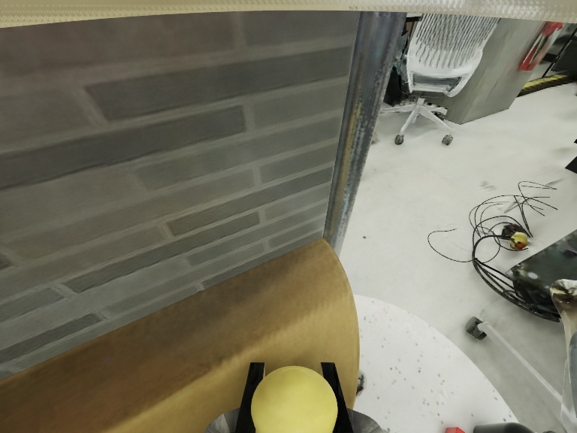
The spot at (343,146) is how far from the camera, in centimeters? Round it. 15 cm
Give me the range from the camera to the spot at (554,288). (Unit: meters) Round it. 0.63 m
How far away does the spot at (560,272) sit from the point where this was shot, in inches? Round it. 35 in
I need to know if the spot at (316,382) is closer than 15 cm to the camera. yes
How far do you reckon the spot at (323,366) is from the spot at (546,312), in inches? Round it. 50 in
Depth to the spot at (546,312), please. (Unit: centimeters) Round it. 89 cm
